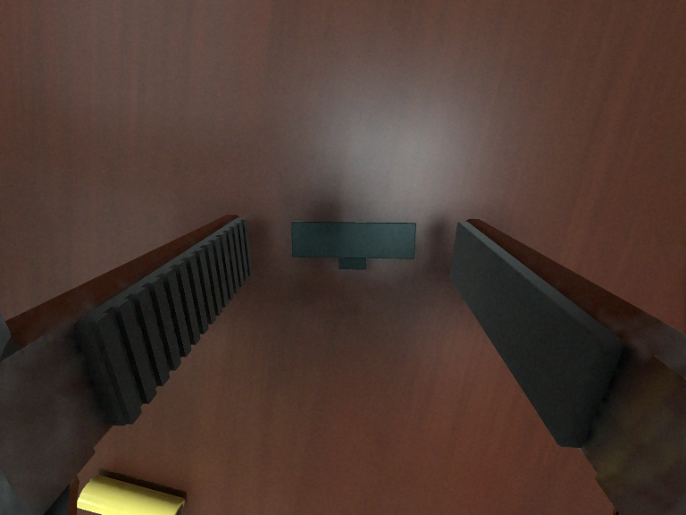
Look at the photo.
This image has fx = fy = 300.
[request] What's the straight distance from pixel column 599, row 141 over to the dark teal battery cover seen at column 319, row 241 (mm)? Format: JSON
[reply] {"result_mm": 120}
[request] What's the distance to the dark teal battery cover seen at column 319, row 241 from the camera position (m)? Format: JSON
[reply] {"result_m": 0.131}
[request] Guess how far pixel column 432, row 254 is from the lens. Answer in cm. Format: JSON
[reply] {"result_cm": 13.2}
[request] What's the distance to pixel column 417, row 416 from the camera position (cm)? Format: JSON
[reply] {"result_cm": 14.8}
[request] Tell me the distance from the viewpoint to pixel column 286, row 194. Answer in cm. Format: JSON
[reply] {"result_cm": 13.1}
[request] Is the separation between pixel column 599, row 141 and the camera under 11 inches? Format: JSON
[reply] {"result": true}
